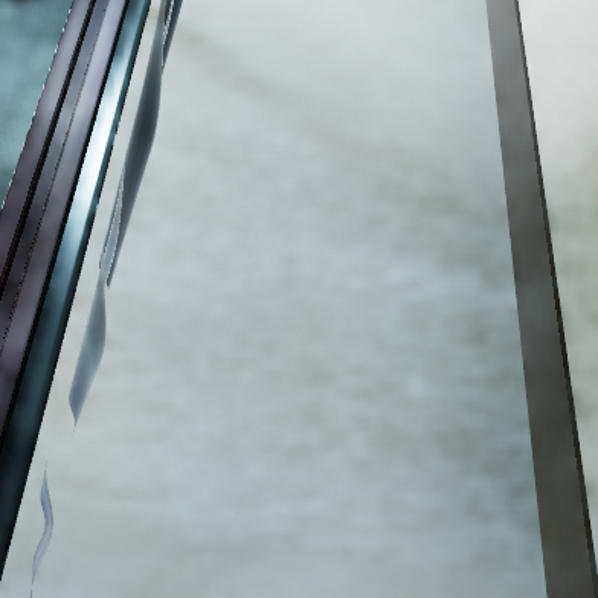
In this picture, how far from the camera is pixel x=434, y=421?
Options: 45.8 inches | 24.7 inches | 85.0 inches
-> 45.8 inches
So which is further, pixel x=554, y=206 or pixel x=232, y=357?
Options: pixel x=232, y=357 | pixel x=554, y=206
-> pixel x=554, y=206
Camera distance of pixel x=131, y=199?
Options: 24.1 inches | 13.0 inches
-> 24.1 inches
